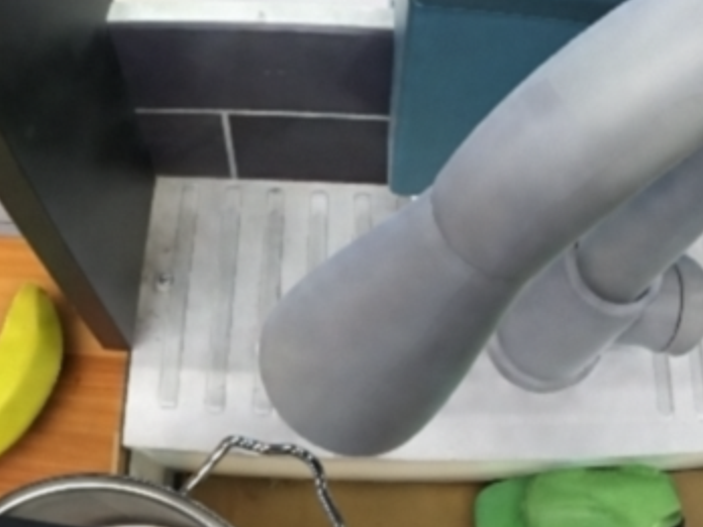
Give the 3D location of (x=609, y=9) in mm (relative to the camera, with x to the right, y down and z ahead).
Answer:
(58, -57, 146)

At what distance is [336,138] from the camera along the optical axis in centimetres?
26.9

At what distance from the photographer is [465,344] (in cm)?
10.5

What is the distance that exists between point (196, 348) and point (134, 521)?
105 millimetres

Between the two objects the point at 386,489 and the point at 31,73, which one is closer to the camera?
the point at 31,73

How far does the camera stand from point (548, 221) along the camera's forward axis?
3.21 inches

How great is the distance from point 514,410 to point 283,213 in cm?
12.4

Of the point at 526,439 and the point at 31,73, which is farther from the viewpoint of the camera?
the point at 526,439

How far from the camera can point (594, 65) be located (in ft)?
0.242

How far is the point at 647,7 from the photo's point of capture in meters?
0.072

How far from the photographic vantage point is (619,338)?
231 mm

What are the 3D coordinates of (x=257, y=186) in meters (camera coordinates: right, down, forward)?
(-0.040, -0.033, 0.298)

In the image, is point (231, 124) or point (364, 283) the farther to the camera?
point (231, 124)

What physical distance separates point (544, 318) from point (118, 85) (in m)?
0.164

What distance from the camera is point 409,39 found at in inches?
6.44

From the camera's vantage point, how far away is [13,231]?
278mm

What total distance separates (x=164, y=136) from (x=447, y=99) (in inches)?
5.03
